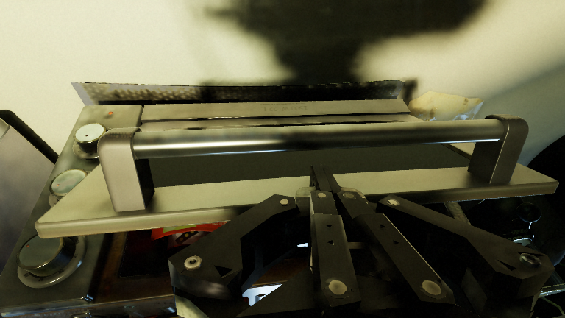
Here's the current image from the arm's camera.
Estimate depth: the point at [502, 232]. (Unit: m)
Close to 0.504 meters.
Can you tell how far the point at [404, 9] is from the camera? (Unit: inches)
12.3 inches or so.
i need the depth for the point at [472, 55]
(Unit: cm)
Looks like 38.1 centimeters.
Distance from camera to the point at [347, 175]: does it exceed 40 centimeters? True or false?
false
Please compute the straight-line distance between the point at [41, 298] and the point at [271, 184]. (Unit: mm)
Close to 186 millimeters.
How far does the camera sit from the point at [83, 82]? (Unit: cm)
About 32.6 centimeters from the camera.
